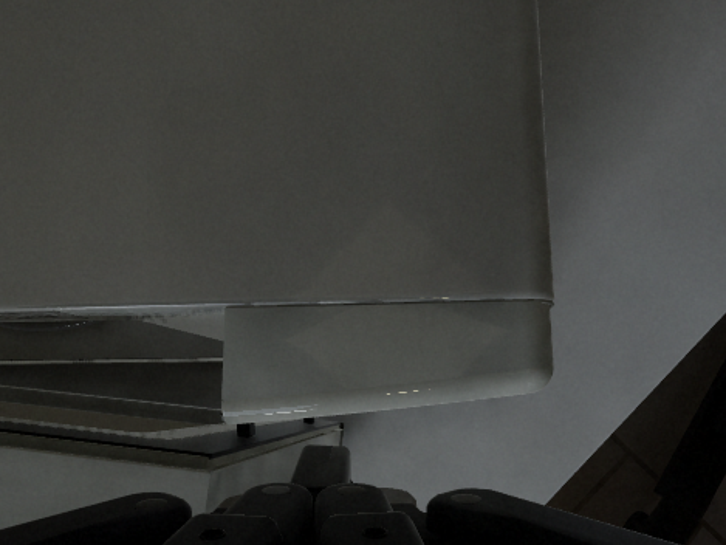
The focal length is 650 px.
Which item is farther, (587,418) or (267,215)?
(587,418)

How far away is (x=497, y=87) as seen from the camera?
0.669 ft

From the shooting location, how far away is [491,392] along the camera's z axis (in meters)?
0.190

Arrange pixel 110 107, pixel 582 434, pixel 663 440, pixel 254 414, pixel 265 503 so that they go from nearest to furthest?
pixel 265 503 < pixel 254 414 < pixel 110 107 < pixel 582 434 < pixel 663 440

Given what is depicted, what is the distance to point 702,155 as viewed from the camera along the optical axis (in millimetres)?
505

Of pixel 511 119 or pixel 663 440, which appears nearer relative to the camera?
pixel 511 119

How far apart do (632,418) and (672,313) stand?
0.777 meters

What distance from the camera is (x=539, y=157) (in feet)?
0.658

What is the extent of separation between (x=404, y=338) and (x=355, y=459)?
319mm

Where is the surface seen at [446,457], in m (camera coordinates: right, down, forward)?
(0.062, 0.137, 0.481)

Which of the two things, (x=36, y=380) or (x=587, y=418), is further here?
(x=36, y=380)

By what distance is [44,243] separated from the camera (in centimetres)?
21.1

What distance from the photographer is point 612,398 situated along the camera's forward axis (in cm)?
47.7

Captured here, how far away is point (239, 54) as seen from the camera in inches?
8.50

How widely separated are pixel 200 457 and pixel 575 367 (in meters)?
0.355

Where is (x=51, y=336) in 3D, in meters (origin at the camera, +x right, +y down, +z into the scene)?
(-0.226, 0.047, 0.473)

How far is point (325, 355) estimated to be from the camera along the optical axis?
19.4 cm

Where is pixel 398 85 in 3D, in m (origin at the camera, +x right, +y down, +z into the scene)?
(0.011, -0.060, 0.208)

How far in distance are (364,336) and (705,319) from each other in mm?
382

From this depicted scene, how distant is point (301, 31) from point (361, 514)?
6.82 inches

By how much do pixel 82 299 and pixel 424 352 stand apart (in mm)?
109

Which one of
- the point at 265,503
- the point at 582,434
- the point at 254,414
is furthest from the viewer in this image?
the point at 582,434

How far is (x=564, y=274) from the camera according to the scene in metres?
0.498
